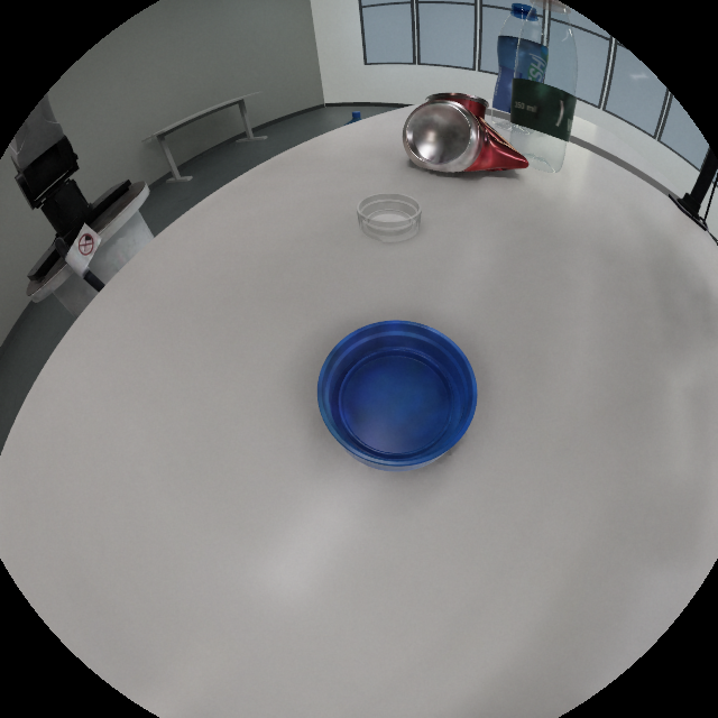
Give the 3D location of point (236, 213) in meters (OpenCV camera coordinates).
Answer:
(-0.079, -0.093, 0.153)

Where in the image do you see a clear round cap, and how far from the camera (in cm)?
[389, 222], 11.0 cm

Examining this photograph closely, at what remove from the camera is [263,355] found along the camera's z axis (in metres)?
0.09

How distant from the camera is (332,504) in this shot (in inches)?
2.64

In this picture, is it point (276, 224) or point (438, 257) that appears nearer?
point (438, 257)

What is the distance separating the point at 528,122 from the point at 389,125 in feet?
0.58

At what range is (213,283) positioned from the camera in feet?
0.38

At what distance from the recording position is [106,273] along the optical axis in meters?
0.24

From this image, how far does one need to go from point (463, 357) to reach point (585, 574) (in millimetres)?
78

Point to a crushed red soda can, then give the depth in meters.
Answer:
(447, 148), 0.152 meters

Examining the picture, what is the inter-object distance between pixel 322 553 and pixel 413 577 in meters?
0.02

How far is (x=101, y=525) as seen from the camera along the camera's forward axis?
0.06m

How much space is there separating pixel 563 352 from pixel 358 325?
3.00 inches

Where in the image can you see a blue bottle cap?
(395, 408)

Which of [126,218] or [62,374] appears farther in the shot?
[126,218]

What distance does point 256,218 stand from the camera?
0.14 m

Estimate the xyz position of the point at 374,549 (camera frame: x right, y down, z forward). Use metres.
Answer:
(0.004, 0.048, 0.060)

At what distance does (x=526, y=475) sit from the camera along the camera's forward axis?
0.07 meters

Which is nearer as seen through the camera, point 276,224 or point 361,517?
point 361,517

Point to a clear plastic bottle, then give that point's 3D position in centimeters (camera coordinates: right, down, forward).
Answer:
(533, 114), at (13.9, -19.4, 13.4)

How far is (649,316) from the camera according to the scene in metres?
0.09
